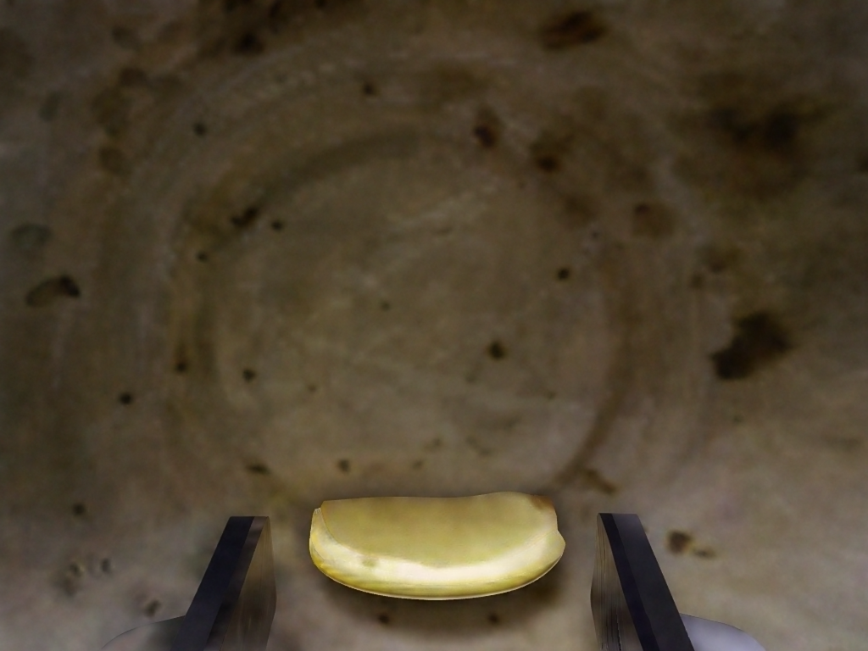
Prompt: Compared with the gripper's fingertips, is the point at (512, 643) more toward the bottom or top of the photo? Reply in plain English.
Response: The point at (512, 643) is nearer the bottom of the photo than the gripper's fingertips.

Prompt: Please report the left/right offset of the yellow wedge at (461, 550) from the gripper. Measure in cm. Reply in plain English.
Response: Roughly 0.6 cm to the right for the yellow wedge at (461, 550).

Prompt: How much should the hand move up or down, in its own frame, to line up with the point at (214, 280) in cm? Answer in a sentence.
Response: It's 4.9 cm up.

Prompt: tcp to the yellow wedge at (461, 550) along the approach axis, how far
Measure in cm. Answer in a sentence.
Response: It's 0.6 cm.

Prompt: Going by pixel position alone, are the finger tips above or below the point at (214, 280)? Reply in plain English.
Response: In the picture, the finger tips are below the point at (214, 280).

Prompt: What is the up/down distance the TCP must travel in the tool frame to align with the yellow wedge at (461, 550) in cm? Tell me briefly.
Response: A correction of 0.7 cm down.

